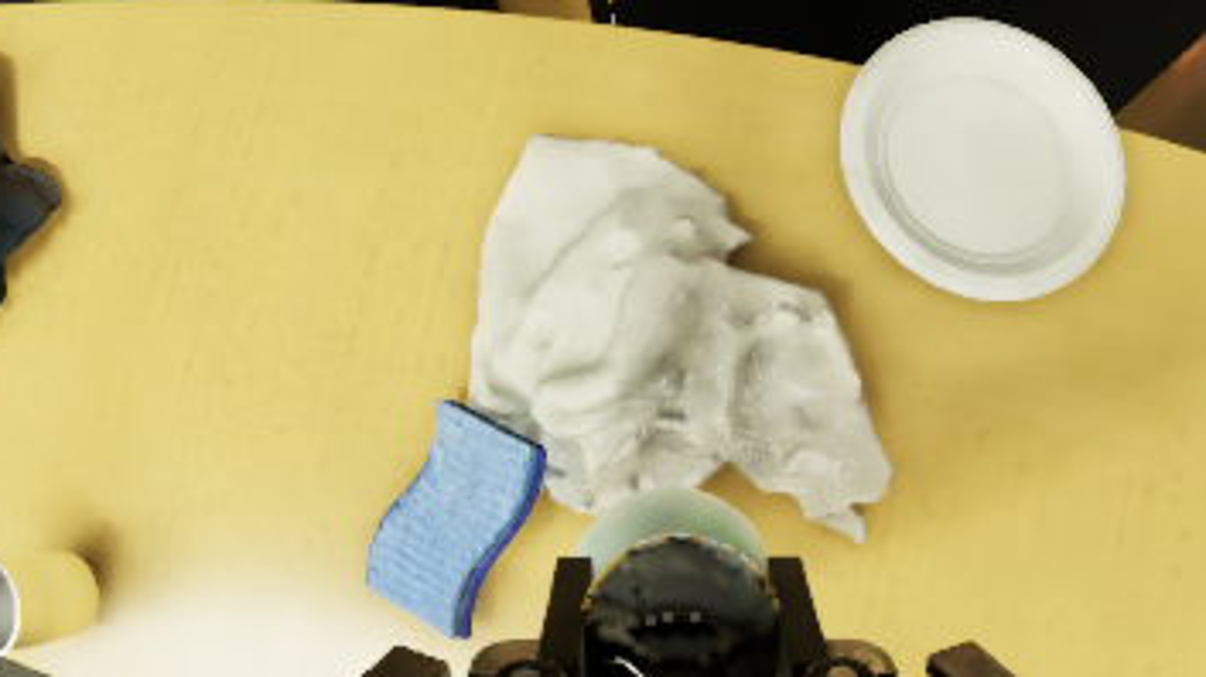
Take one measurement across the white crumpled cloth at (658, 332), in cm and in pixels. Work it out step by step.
Actual size ≈ 19.4 cm
Endpoints: (478, 314), (853, 353)
Apparent size = √((853 - 478)² + (353 - 314)²) = 377 px
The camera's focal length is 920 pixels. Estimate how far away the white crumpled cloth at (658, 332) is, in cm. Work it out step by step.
Distance = focal length × actual size / apparent size = 920 × 19.4 / 377 = 47.3 cm
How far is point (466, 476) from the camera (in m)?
0.46
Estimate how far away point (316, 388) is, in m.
0.49
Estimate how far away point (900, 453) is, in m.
0.48
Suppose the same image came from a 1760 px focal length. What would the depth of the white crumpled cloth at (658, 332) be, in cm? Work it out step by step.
Distance = focal length × actual size / apparent size = 1760 × 19.4 / 377 = 90.6 cm
